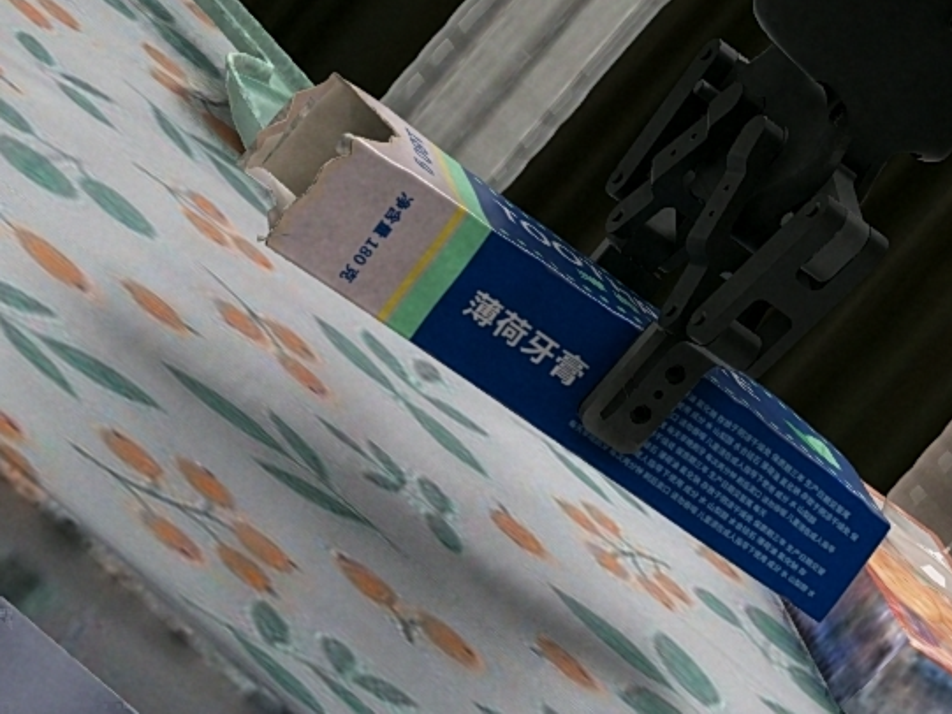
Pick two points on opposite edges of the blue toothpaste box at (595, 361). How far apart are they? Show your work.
Physical span: about 22.9 cm
Edge pixels: (259, 130), (872, 552)
Span in pixels = sqrt((872 - 259)^2 + (552 - 130)^2) = 744 px
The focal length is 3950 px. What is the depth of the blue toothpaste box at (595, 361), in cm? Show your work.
Depth = focal length * physical span / span in pixels = 3950 * 22.9 / 744 = 121.6 cm
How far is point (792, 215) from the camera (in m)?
1.132
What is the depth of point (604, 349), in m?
1.171
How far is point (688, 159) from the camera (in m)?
1.195
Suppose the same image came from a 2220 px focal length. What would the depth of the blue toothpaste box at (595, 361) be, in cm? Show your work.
Depth = focal length * physical span / span in pixels = 2220 * 22.9 / 744 = 68.3 cm
